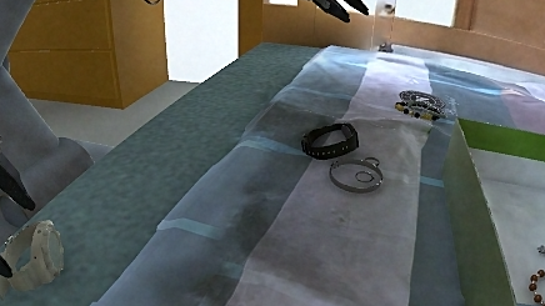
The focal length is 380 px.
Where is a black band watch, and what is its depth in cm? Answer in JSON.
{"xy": [339, 146], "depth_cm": 43.5}
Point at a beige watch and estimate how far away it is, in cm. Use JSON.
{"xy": [44, 255], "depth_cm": 25.7}
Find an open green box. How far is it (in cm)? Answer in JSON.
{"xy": [535, 171], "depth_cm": 39.7}
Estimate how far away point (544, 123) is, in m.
0.578
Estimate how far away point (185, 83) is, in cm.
205.8
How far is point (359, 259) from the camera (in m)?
0.312
